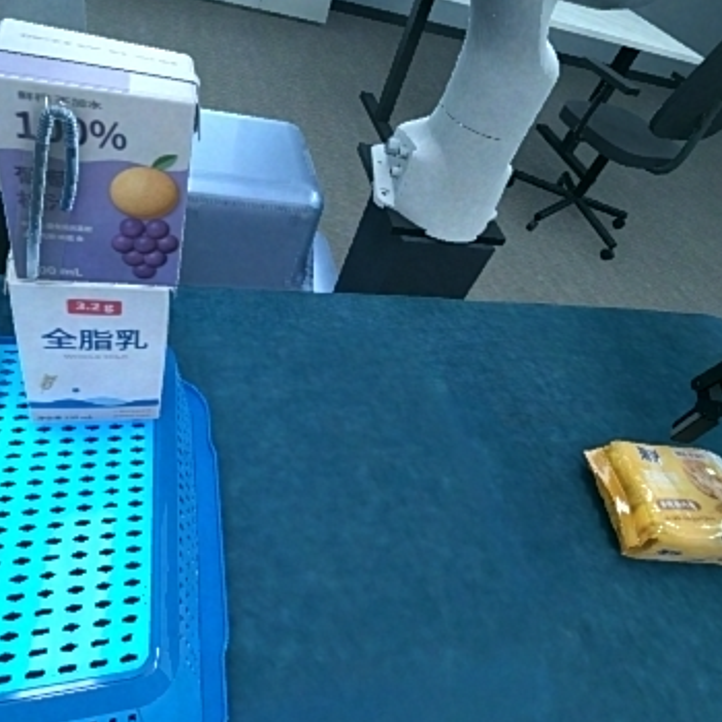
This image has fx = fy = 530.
- What's the front-to-back distance from the blue basket @ (168, 694) to the surface at (487, 372), relative to the camera, in millimeters? Leave out the unit.
= 325
- How far is the white drink carton @ (79, 368) from me, looking through this camera, in millimeters? Leave out the unit.
= 250
- How far are the surface at (116, 67) and the blue basket @ (168, 694) from each other, in millimeters? Leave out the unit.
= 256
- Need the farther of the surface at (256, 551) and the yellow snack pack @ (650, 489) from the camera.
= yellow snack pack @ (650, 489)
- Looking at this photo, is the surface at (518, 659) farther from the camera than the surface at (527, 5)? Answer yes or no.
= No
- Quick sanity check: the surface at (116, 67) more than 100 mm out from the camera? Answer yes or no.
= Yes
